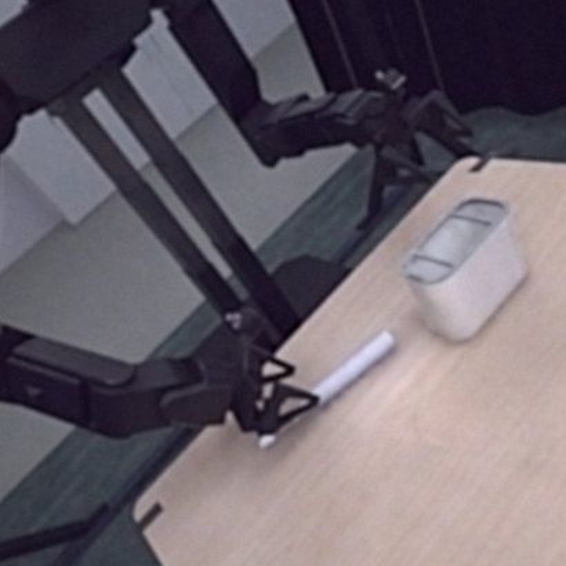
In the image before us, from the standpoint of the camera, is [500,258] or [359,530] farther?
[500,258]

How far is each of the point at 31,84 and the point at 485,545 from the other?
845 millimetres

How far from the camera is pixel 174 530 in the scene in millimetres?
689

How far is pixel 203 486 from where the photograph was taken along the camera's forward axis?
0.72 metres

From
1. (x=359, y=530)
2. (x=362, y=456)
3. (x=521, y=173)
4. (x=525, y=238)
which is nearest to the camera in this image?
(x=359, y=530)

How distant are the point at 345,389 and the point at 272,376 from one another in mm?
100

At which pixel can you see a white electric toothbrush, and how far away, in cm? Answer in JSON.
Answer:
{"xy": [341, 376], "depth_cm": 70.8}

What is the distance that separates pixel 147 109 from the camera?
105.0 centimetres

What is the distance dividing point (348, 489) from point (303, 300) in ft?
3.11

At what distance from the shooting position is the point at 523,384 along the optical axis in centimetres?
59.5

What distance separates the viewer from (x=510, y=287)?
690 mm

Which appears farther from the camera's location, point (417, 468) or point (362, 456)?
point (362, 456)

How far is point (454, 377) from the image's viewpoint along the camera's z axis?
0.65 meters

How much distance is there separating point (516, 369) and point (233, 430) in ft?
1.28

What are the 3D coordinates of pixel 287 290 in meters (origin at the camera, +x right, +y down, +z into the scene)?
(0.015, 0.025, 1.608)

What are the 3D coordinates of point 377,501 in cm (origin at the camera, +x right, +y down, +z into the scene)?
(10.4, 24.0, 58.0)

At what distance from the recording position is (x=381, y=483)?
0.59 meters

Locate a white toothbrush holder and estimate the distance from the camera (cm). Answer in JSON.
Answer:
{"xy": [438, 271], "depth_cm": 71.2}

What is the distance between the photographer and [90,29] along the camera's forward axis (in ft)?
2.77
